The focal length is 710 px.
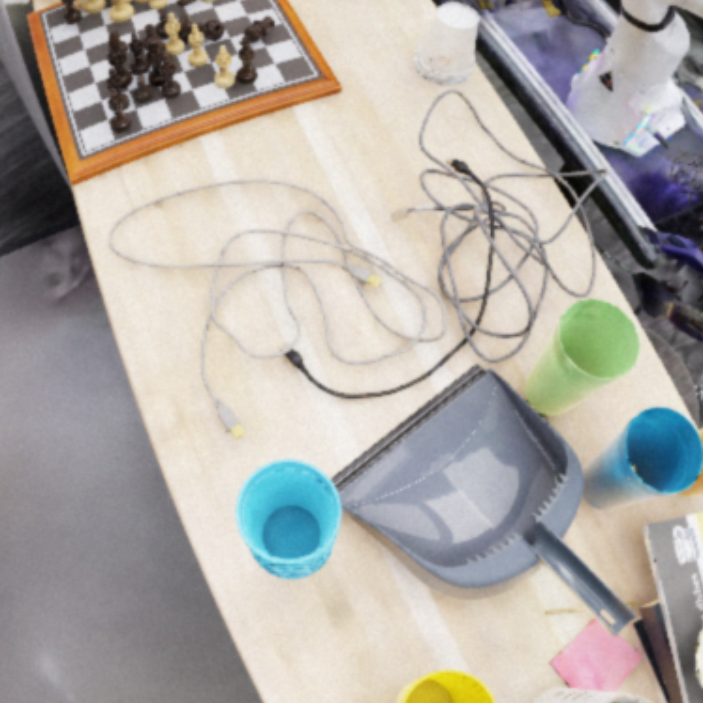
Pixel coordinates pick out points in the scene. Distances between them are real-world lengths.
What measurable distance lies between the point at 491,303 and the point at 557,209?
180 millimetres

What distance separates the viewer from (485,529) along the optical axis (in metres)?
0.73

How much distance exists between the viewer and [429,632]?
0.68m

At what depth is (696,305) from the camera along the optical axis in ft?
6.60

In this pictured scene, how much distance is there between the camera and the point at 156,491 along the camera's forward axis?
168.5 cm

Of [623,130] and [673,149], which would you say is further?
[673,149]

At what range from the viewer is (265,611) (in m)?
0.68

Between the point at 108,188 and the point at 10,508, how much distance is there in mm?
1118

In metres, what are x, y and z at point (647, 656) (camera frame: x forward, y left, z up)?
(0.663, -0.312, -0.325)

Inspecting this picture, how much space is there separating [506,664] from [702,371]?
5.078 ft

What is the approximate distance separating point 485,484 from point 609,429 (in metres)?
0.17

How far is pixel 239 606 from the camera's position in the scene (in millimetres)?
682

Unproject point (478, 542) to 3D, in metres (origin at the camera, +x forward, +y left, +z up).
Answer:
(0.720, -0.132, -0.200)

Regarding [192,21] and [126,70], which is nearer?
[126,70]

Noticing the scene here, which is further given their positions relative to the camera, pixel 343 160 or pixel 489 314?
pixel 343 160

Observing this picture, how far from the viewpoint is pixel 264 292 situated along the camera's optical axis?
822 mm

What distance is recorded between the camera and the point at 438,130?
93.9cm
